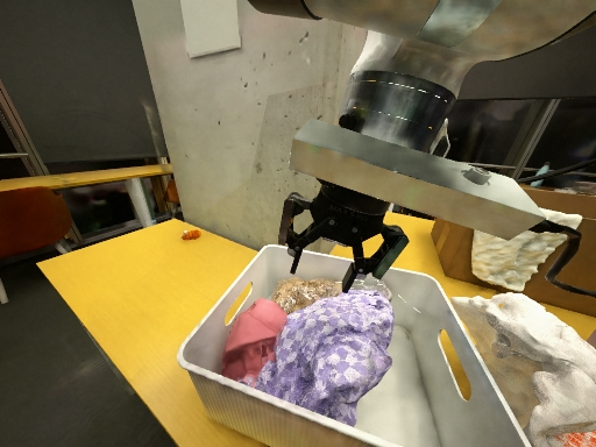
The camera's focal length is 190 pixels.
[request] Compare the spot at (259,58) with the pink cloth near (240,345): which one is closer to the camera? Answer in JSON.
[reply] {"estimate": "pink cloth near (240,345)"}
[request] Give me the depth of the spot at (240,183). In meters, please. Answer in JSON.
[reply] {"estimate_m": 0.671}
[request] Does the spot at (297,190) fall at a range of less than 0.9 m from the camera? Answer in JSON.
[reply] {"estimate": true}
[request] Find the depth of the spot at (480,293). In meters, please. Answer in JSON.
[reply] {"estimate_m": 0.580}
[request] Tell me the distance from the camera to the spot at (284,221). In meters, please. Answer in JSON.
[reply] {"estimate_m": 0.218}
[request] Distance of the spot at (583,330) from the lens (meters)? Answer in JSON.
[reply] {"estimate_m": 0.480}
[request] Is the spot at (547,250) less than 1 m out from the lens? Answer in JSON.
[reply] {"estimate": true}
